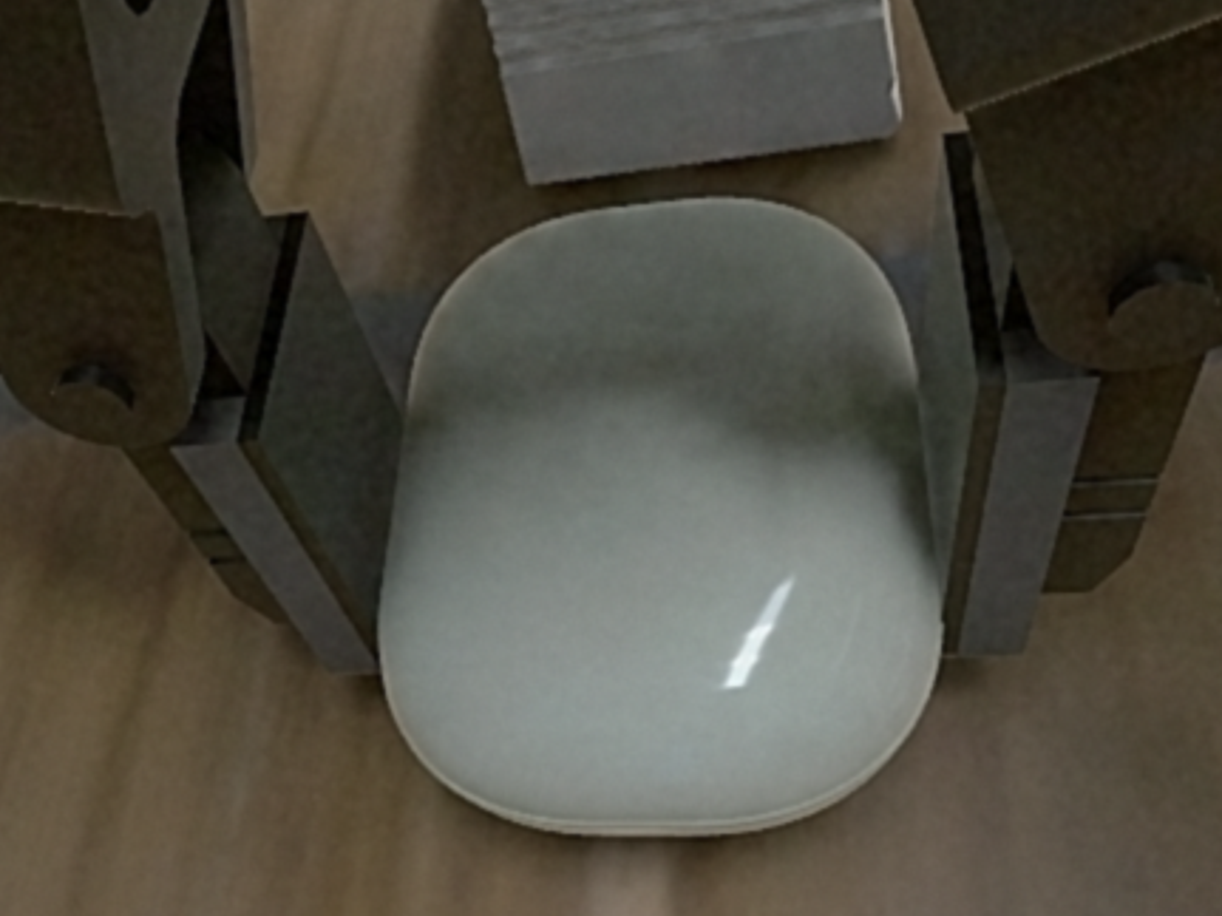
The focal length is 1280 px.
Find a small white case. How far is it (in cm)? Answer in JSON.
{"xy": [741, 534], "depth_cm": 9.4}
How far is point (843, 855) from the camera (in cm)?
11.0
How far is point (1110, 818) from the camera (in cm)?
10.7
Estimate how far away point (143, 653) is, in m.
0.138
